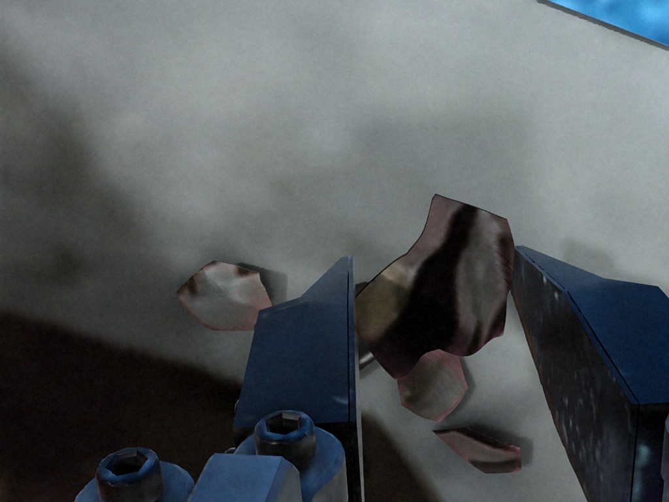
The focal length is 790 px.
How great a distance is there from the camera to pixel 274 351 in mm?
90

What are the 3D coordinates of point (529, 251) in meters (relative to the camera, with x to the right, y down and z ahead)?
(0.031, 0.000, 0.125)

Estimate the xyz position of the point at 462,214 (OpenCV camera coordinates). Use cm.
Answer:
(2.1, -0.6, 12.7)

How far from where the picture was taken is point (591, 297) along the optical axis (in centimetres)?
9.7

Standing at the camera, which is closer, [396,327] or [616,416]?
[616,416]

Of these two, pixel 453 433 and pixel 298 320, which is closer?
pixel 298 320

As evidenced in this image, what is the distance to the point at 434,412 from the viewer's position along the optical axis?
226 mm

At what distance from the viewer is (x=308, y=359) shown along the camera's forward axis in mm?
87

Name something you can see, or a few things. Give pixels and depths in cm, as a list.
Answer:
- small grey scrap (236, 287): 20.4 cm

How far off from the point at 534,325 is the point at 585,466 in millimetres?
27

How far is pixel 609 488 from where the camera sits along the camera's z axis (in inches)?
3.30

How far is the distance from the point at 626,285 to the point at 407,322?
38mm

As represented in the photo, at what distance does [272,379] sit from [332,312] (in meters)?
0.016

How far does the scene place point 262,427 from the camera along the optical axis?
6.8 centimetres

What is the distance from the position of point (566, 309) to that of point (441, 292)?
0.034 meters

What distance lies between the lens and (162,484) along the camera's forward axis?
0.065m

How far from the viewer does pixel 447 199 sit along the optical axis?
0.417ft

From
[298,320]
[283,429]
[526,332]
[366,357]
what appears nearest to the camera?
[283,429]
